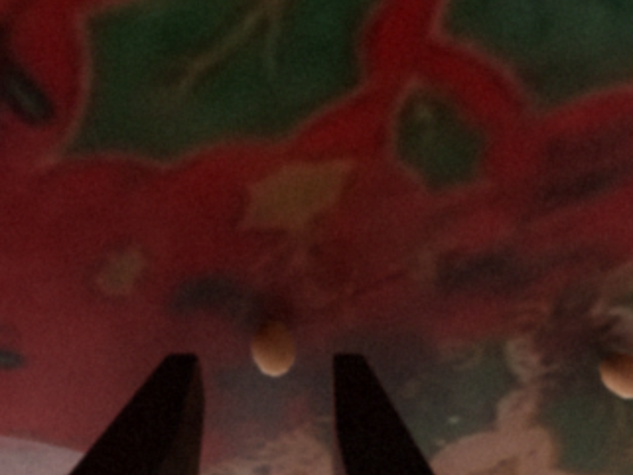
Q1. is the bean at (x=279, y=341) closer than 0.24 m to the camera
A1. Yes

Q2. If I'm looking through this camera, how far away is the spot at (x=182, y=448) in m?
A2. About 0.085 m

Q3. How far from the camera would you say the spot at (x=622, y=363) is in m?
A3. About 0.103 m

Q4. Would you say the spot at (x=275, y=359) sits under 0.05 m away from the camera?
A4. No

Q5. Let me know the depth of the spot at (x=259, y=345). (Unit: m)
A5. About 0.099 m

